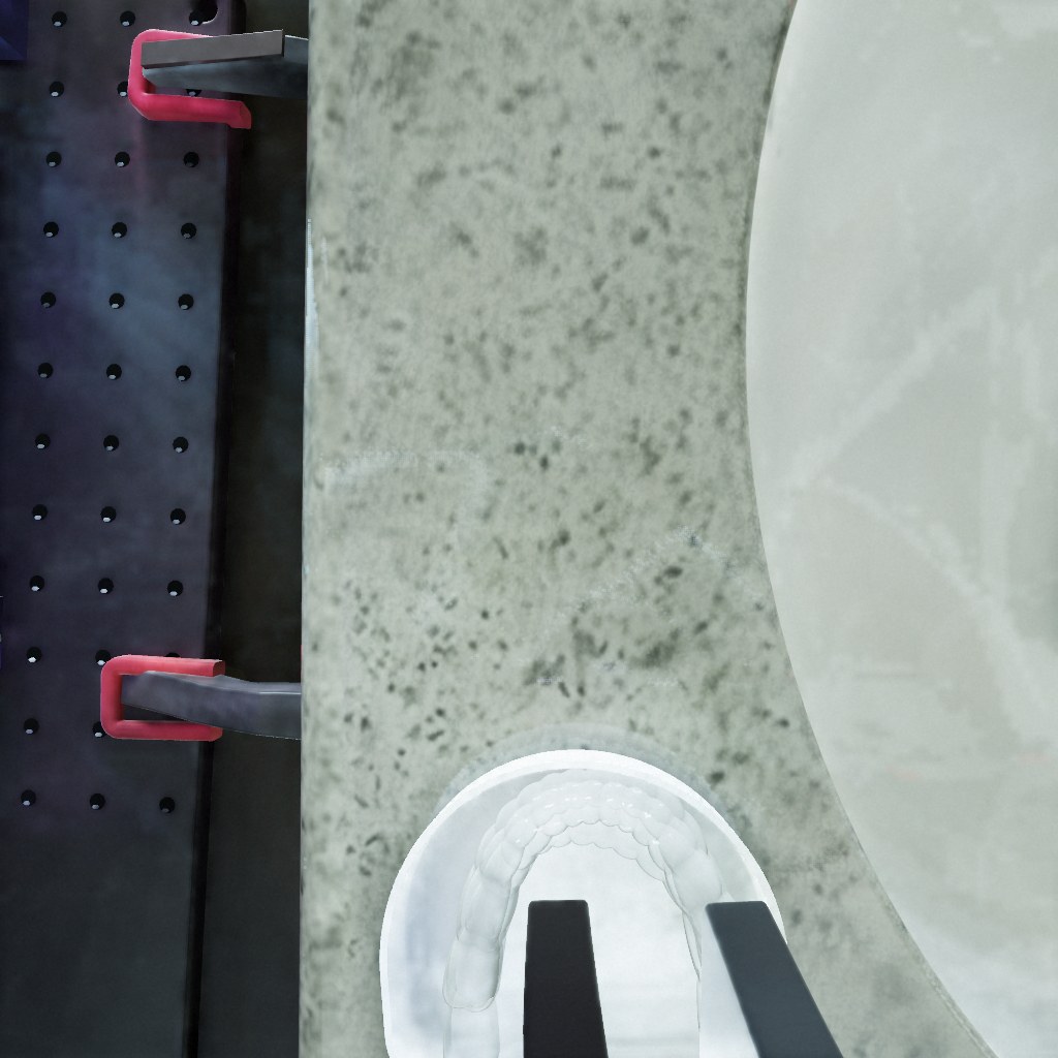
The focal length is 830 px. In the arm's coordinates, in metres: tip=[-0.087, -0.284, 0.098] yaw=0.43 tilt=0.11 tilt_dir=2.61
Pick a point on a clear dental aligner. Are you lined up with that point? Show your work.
Clear dental aligner: pixel (484, 948)
Going straight down, the gripper lands at: (616, 825)
Error right in the picture ≈ -0.026 m
Error up in the picture ≈ -0.025 m
Picture right, in the arm's axes = (cos(yaw), sin(yaw)) = (cos(0.43), sin(0.43)) = (0.909, 0.417)
Picture up, in the arm's axes = (-sin(yaw), cos(yaw)) = (-0.417, 0.909)
Move = error right × picture right + error up × picture up = -0.026 × (0.909, 0.417) + (-0.025) × (-0.417, 0.909) = (-0.013, -0.034) m
Goal = tip + move = (-0.087, -0.284) + (-0.013, -0.034) = (-0.100, -0.318) m
Distance to move = √((-0.013)² + (-0.034)²) = 0.036 m
Lined up (within 0.02 m)? 0.036 ≥ 0.02, so no
